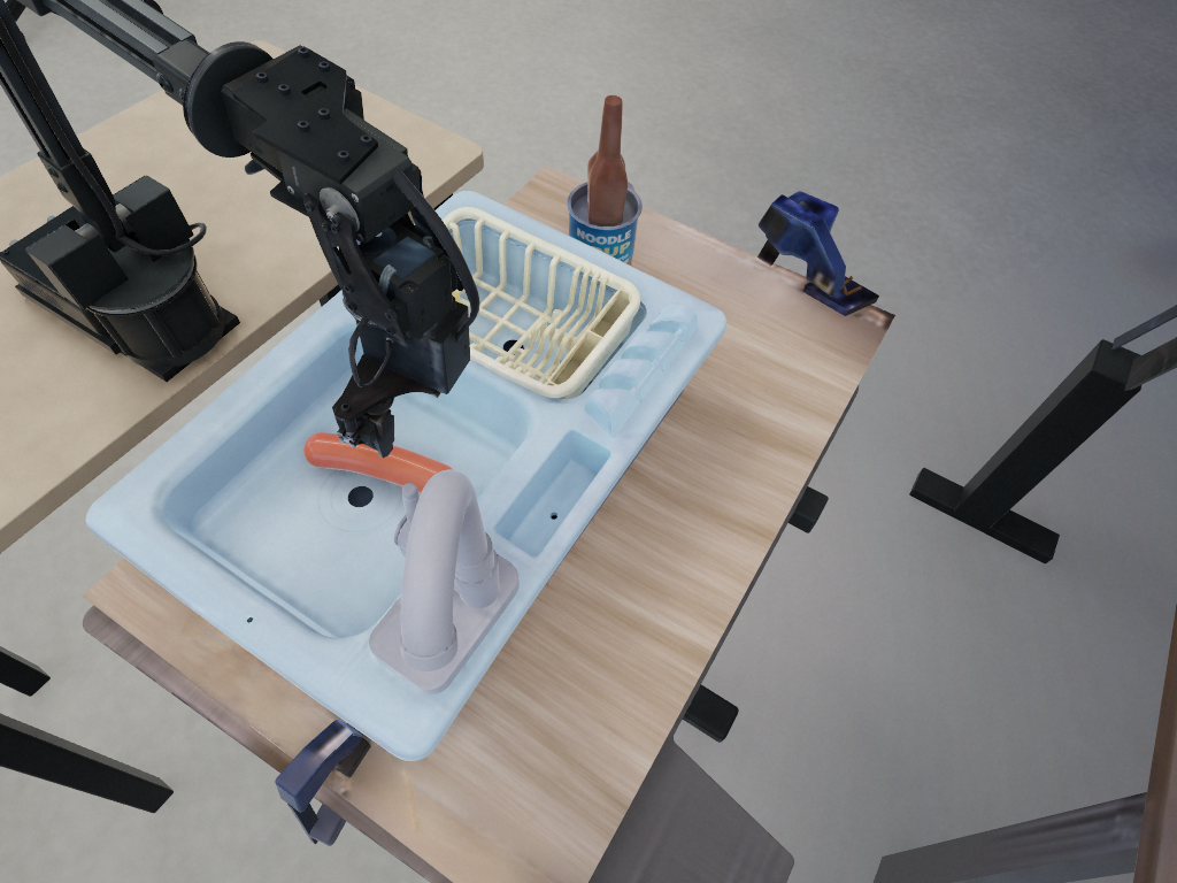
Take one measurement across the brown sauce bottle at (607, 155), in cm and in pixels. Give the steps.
Actual size ≈ 10.8 cm
Opposite edges: (607, 96), (607, 224)
Size in pixels = 224 - 96 = 128 px
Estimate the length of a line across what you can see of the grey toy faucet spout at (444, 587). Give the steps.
Actual size ≈ 8.2 cm
Opposite edges: (431, 671), (464, 473)
Size in pixels = sqrt((464 - 431)^2 + (671 - 473)^2) = 201 px
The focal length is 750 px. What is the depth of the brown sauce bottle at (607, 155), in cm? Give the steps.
Distance = focal length * actual size / size in pixels = 750 * 10.8 / 128 = 63.3 cm
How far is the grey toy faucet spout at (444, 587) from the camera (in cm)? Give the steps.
Distance = focal length * actual size / size in pixels = 750 * 8.2 / 201 = 30.6 cm
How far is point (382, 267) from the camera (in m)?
0.332
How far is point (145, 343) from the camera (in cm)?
63.7
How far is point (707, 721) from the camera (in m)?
1.113
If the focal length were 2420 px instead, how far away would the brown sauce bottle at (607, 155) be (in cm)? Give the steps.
Distance = focal length * actual size / size in pixels = 2420 * 10.8 / 128 = 204.2 cm
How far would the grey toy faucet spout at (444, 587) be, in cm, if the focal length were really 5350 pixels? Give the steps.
Distance = focal length * actual size / size in pixels = 5350 * 8.2 / 201 = 218.3 cm
